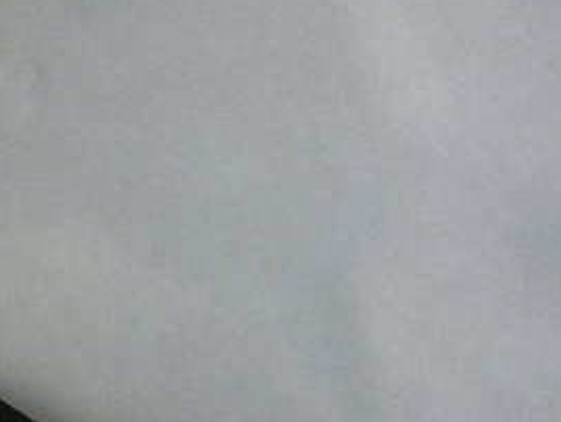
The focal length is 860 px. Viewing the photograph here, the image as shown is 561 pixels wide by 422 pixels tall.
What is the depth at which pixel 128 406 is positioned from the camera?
0.154 meters

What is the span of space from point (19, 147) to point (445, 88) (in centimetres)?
8.8

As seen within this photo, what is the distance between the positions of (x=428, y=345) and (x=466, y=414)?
0.58 inches

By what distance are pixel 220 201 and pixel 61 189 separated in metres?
0.030

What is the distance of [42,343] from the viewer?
0.502 feet

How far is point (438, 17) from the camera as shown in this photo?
0.618ft

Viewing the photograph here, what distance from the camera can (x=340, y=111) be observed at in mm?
178

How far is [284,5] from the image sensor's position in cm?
18.1

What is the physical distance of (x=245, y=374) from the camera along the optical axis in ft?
0.524

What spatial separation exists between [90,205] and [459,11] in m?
0.090

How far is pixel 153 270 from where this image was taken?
161 millimetres

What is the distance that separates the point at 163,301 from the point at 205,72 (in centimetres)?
4.7

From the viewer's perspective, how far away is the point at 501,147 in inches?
7.22

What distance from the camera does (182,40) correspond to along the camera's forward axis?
0.571 ft

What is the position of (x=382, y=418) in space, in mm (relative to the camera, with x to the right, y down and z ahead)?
(19, 39, 163)

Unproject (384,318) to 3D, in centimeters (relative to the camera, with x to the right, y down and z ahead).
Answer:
(2.0, 2.1, 16.8)

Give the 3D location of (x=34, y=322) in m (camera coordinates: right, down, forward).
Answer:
(-0.045, 0.020, 0.154)
